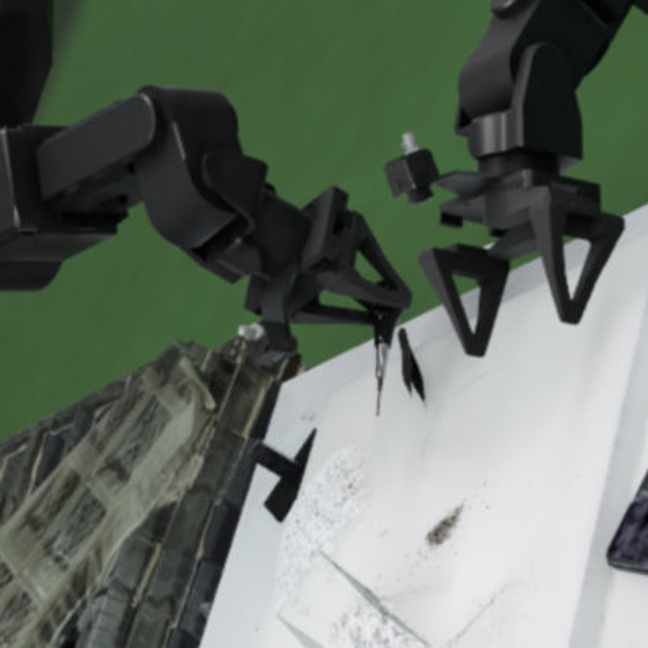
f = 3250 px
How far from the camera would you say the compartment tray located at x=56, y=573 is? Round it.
about 9 feet
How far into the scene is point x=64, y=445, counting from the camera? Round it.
about 9 feet
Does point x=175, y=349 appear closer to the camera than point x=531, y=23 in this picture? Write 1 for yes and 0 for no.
0
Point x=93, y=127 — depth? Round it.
about 8 feet
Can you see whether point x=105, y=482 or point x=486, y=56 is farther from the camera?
point x=105, y=482
